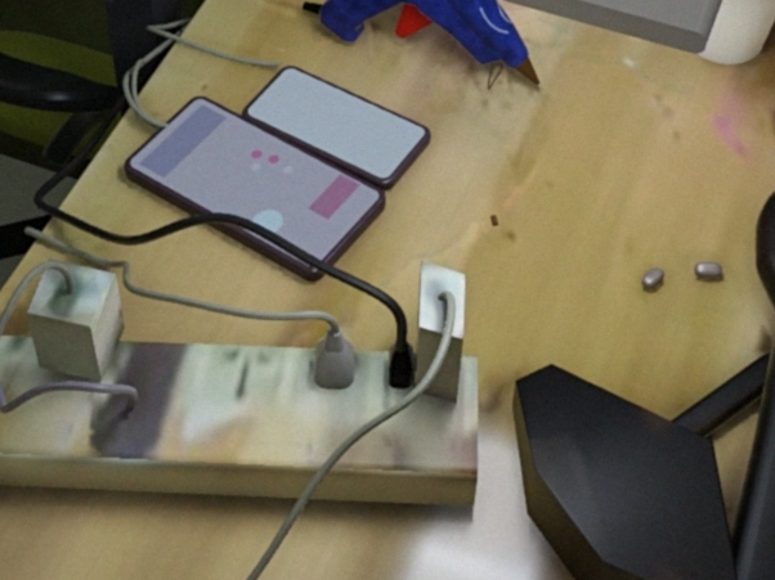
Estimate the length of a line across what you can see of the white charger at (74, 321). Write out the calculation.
Actual size ~ 6.1 cm
Endpoints: (63, 372), (88, 267)
Size in pixels = sqrt((88 - 63)**2 + (372 - 267)**2) = 108 px
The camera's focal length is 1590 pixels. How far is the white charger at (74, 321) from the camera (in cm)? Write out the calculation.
Depth = focal length * actual size / size in pixels = 1590 * 6.1 / 108 = 89.8 cm
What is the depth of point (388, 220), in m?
0.968
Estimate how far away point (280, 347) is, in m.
0.866
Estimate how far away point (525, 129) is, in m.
1.016
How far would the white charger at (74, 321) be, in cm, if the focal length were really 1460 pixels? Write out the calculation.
Depth = focal length * actual size / size in pixels = 1460 * 6.1 / 108 = 82.5 cm
